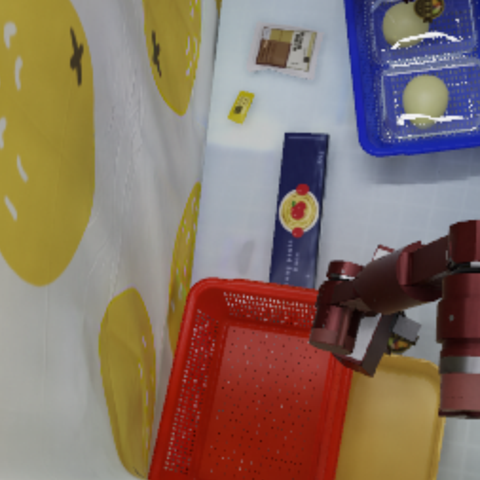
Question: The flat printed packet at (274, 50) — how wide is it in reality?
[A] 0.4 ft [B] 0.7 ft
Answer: [A]

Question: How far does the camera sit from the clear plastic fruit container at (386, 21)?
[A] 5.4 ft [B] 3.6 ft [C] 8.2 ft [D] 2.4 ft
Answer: [A]

